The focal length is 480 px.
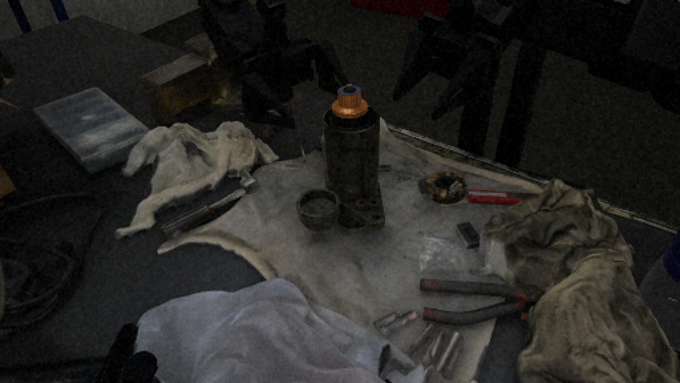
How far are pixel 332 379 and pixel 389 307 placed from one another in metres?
0.20

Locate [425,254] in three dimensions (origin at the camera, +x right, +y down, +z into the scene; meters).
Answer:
(0.100, 0.074, 0.560)

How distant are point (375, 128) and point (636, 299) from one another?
297 millimetres

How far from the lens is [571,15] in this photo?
23.46 inches

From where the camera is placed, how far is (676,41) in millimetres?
555

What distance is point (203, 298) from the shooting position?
0.46 meters

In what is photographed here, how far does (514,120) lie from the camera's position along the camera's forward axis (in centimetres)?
107.1

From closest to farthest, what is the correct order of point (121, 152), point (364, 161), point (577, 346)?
point (577, 346) < point (364, 161) < point (121, 152)

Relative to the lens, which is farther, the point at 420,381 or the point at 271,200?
the point at 271,200

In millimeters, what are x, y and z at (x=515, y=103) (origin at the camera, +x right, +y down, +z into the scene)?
(384, -193, 1047)

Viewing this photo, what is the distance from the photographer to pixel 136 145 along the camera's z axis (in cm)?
71.9

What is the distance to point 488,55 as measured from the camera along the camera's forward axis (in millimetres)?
515

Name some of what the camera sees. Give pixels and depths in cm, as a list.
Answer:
- copper-coloured stepped cylinder [357, 116]: 50.6 cm
- grey rag [577, 242]: 48.8 cm
- grey metal motor housing [355, 196]: 55.6 cm
- dark cables [4, 325]: 49.3 cm
- white rag [182, 162]: 65.0 cm
- clear storage tray [97, 134]: 72.8 cm

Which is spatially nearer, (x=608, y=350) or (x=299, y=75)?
(x=608, y=350)

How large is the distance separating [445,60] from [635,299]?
32.7 centimetres

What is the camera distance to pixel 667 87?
0.62 meters

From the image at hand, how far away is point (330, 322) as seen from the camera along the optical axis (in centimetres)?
49.1

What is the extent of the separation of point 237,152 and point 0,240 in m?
0.30
